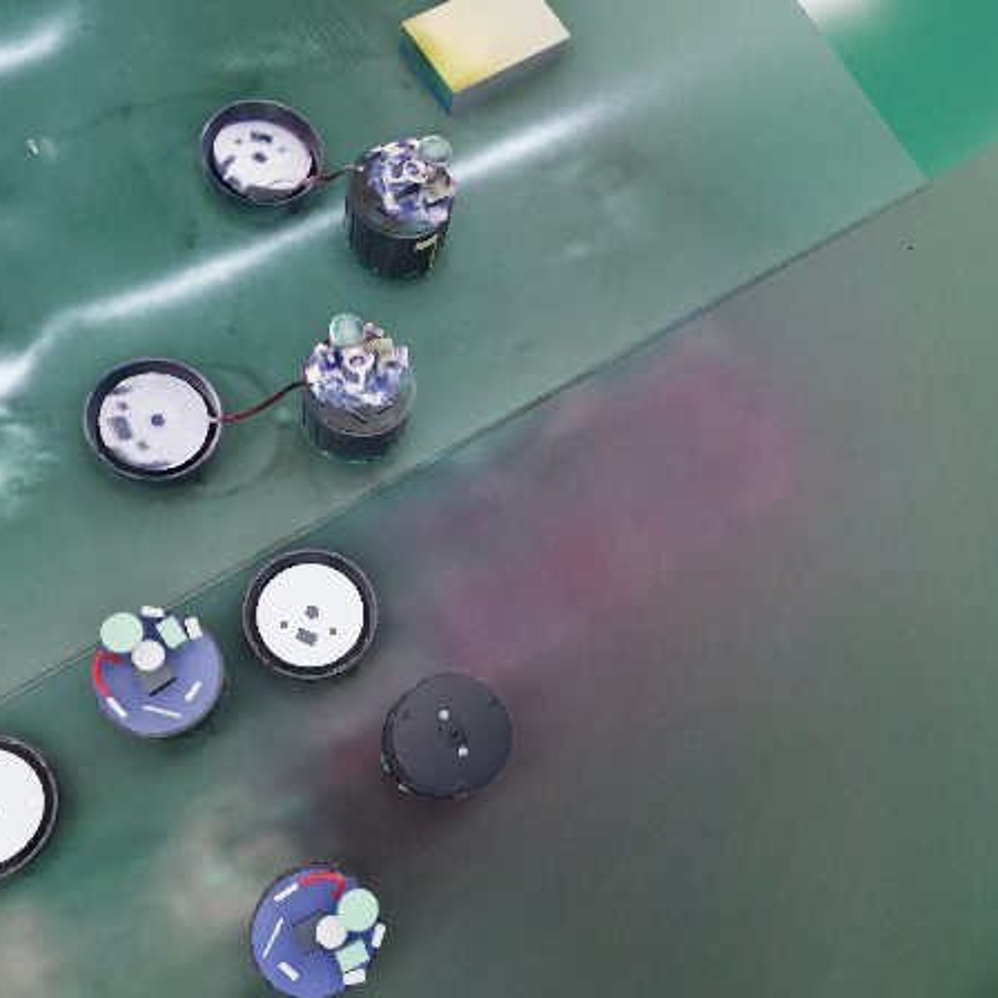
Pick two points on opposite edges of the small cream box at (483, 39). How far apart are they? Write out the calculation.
Actual span ≈ 9.4 cm
Opposite edges: (416, 74), (549, 7)
Apparent span = √((549 − 416)² + (74 − 7)²) = 149 px
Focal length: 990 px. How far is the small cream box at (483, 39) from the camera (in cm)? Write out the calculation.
Distance = focal length × actual span / apparent span = 990 × 9.4 / 149 = 62.5 cm
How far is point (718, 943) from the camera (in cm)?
52.4
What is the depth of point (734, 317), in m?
0.62
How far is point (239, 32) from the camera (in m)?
0.59
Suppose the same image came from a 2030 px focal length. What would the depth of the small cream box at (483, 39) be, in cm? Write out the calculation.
Distance = focal length × actual span / apparent span = 2030 × 9.4 / 149 = 128.1 cm
